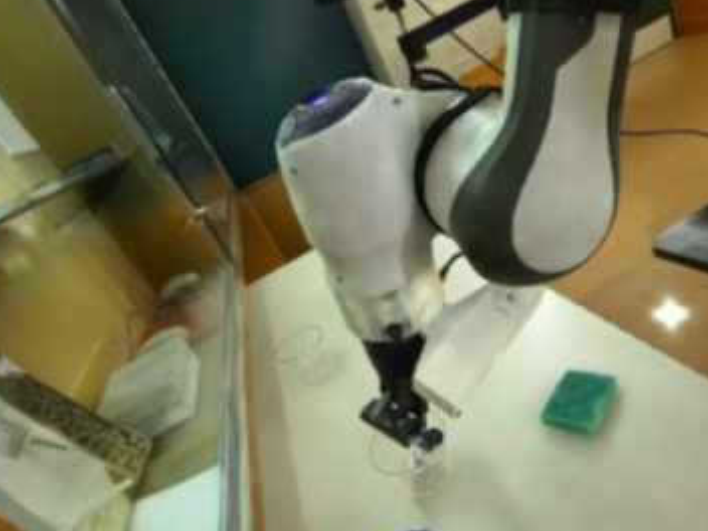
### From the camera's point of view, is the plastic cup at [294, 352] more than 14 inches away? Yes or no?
yes

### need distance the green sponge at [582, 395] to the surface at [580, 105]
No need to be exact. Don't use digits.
sixteen inches

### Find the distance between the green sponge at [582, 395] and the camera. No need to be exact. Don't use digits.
twenty-two inches

